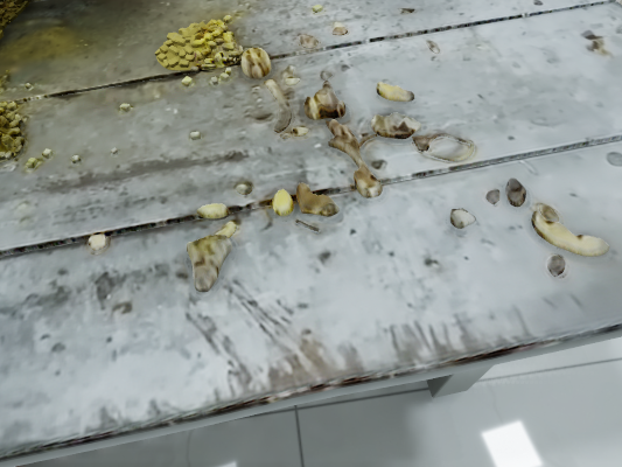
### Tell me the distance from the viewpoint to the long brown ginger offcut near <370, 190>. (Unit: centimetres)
19.5 centimetres

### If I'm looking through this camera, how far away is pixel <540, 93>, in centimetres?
22.6 centimetres

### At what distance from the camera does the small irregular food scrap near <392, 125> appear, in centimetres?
21.4 centimetres

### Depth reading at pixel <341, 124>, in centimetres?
22.0 centimetres

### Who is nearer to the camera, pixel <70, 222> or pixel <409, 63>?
pixel <70, 222>

